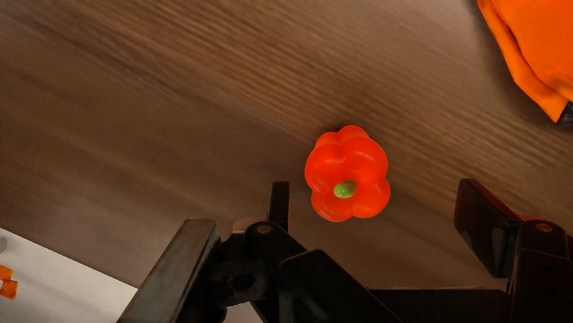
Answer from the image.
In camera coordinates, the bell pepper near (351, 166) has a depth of twenty centimetres.
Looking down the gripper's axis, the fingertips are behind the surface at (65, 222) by nine centimetres.
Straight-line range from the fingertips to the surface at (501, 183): fourteen centimetres.
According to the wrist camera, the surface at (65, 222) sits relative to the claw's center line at seven centimetres down.
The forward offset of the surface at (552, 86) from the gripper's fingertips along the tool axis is seven centimetres.
